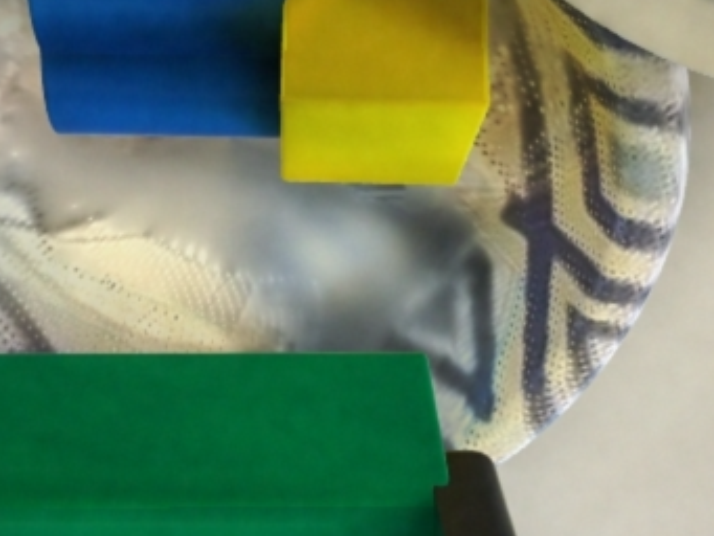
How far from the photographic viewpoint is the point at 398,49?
154 millimetres

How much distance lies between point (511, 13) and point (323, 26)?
3.9 centimetres

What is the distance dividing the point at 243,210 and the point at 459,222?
42 mm

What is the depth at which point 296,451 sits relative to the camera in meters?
0.11

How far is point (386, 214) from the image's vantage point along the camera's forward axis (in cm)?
21.2

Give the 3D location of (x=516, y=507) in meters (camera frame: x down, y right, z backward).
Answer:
(0.059, 0.039, -0.261)

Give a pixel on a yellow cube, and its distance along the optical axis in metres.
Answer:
(367, 88), 0.152 metres

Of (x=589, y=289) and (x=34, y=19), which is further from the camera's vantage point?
(x=589, y=289)

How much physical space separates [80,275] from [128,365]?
10.3 centimetres

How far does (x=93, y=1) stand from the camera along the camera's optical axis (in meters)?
0.15

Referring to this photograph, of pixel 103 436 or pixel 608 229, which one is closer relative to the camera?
pixel 103 436

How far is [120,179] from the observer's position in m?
0.20

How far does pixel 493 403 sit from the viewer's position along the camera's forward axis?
0.20 m

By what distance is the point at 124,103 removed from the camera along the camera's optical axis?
6.50 inches

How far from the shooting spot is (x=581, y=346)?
185 millimetres

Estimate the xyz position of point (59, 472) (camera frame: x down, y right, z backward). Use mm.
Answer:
(20, -29, -102)

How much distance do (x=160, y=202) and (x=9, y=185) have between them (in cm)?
2.9

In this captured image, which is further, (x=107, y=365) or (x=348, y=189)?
(x=348, y=189)
